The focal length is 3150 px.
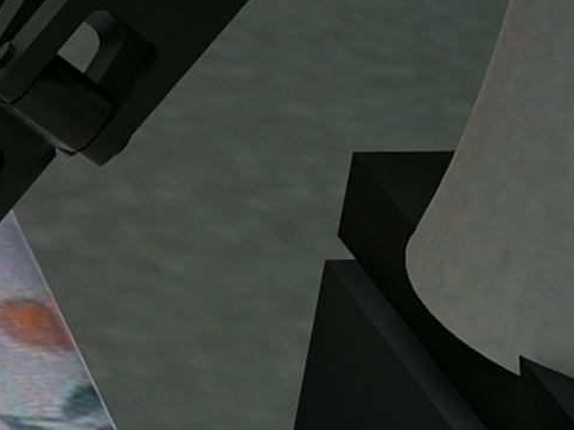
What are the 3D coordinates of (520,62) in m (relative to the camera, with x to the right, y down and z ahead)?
(0.062, -0.040, 0.833)

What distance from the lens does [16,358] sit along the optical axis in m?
0.84

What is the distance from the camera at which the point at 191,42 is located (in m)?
0.53

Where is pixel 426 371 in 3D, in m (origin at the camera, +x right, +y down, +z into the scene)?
(0.039, 0.043, 0.874)

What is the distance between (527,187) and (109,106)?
305 millimetres

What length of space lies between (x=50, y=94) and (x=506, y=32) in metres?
0.33

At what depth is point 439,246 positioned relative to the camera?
0.86 m

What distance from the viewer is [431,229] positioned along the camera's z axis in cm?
87.0

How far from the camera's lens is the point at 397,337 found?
0.89 m

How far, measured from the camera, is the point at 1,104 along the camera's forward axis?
0.55 metres

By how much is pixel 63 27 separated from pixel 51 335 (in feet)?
1.09

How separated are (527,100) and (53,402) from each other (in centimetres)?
14.7

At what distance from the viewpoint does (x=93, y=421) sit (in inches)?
32.11

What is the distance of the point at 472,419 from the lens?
2.800 ft

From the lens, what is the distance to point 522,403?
830 millimetres

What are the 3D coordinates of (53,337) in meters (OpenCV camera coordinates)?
(-0.063, 0.033, 0.853)
